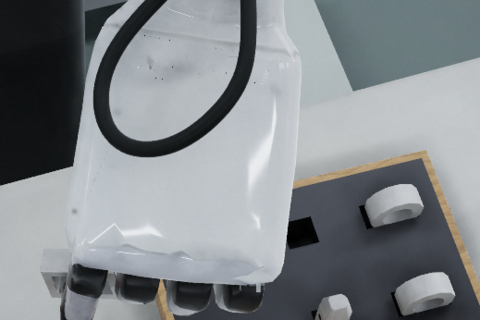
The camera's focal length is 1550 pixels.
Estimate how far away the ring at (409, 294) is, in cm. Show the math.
Physical span ~ 2.6 cm
Edges: (396, 299), (451, 285)
Span in pixels = sqrt((451 - 396)**2 + (299 - 285)**2) = 57 px
Distance = focal length * physical span / span in pixels = 1550 * 2.6 / 57 = 70.7 cm
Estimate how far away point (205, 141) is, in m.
0.546
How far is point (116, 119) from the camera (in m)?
0.543
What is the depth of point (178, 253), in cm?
55.4
